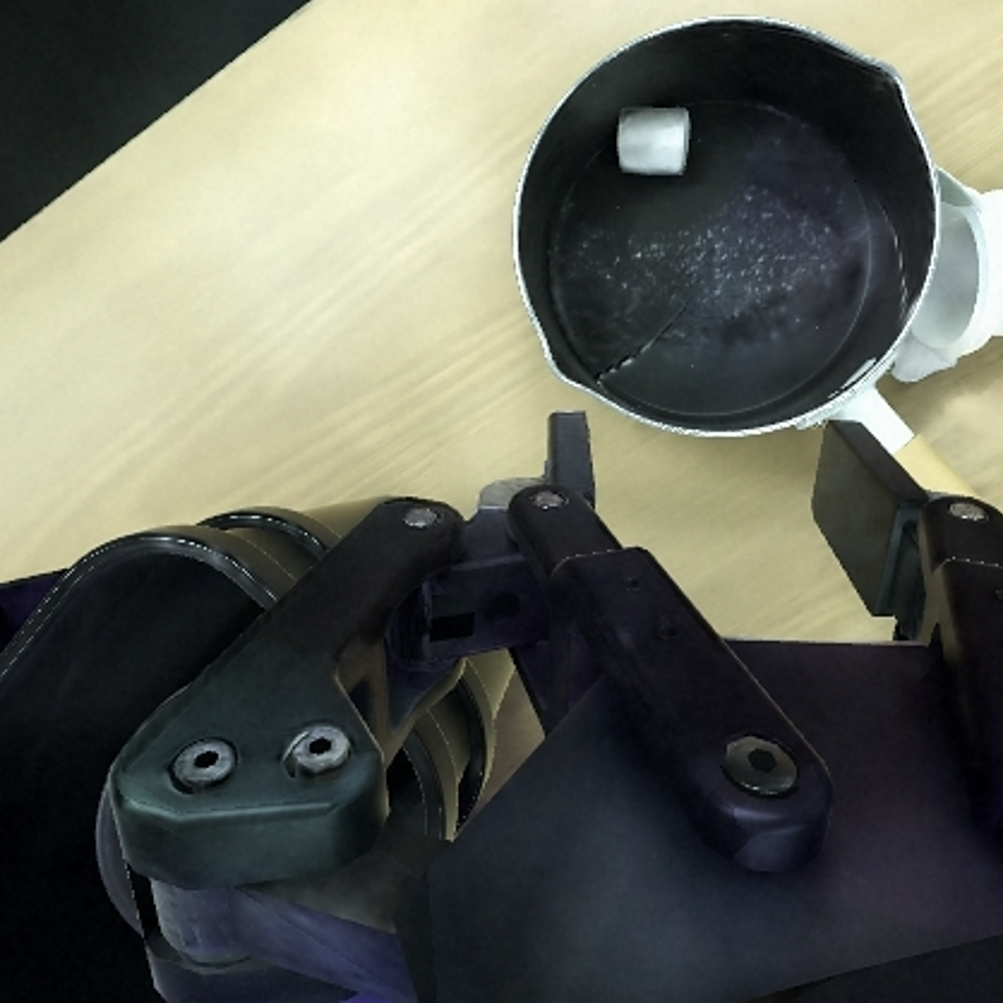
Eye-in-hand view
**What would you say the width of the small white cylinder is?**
Looks like 0.032 m.

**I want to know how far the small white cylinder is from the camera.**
Roughly 0.374 m from the viewpoint.

